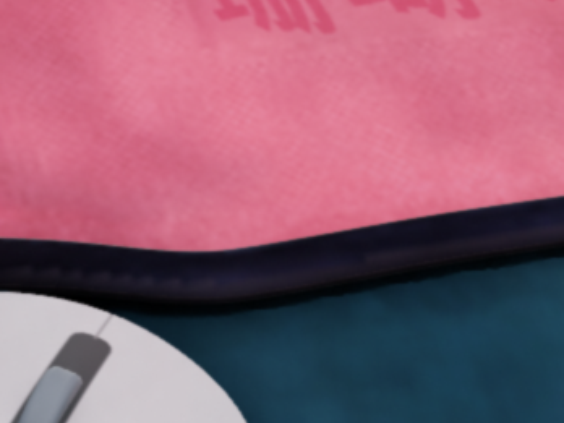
- lens-to-point at [125, 261] distance (cm): 28.1
- line length the point at [221, 62] to the point at [357, 0] (cm): 2.9
- viewer distance to the point at [462, 352] (cm): 29.2
- range to the point at [300, 260] (cm): 28.7
- the point at [125, 261] to the point at [499, 65] dist (cm): 7.8
- the point at [357, 0] z-depth (cm): 32.4
